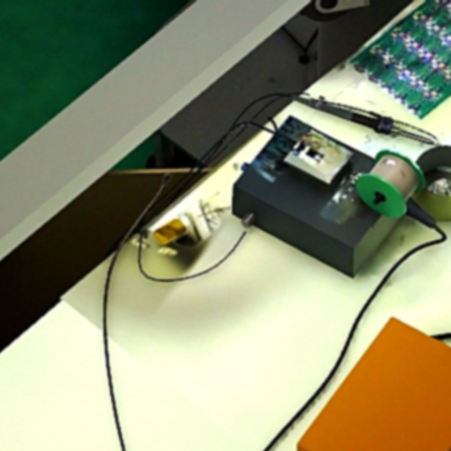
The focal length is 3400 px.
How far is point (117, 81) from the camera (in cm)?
402.8
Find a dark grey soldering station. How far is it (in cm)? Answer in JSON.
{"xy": [311, 194], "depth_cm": 455.2}
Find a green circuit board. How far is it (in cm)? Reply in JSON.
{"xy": [375, 63], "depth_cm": 476.8}
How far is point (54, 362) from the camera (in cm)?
447.6
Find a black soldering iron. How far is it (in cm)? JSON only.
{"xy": [382, 122], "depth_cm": 468.7}
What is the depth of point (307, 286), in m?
4.554
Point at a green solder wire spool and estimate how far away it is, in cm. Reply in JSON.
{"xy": [384, 175], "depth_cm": 448.8}
